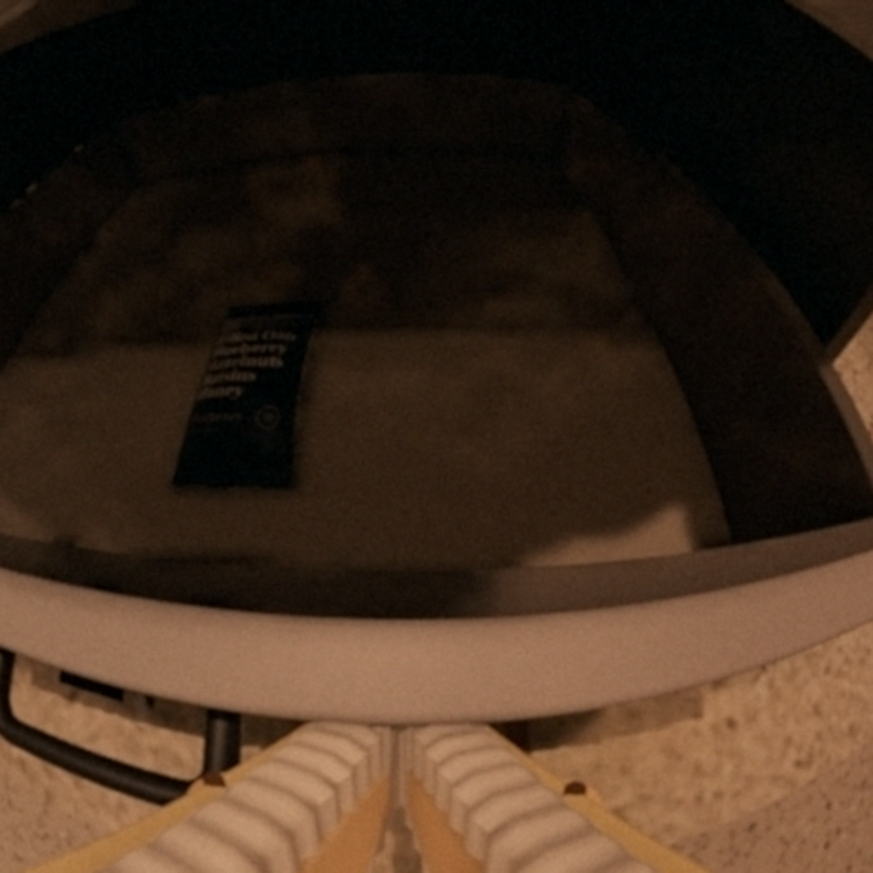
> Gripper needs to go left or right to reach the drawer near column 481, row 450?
right
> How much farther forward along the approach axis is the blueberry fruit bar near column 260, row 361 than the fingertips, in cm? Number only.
12.9
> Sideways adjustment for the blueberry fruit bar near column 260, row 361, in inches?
left 3.0
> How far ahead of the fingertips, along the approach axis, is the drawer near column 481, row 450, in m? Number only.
0.119
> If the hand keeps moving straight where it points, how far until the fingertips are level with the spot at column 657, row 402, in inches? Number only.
5.3
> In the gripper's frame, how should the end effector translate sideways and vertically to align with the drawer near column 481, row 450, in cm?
right 3.6 / up 6.7
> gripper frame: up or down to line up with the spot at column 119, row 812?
down
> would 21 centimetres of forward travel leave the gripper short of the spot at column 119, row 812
no
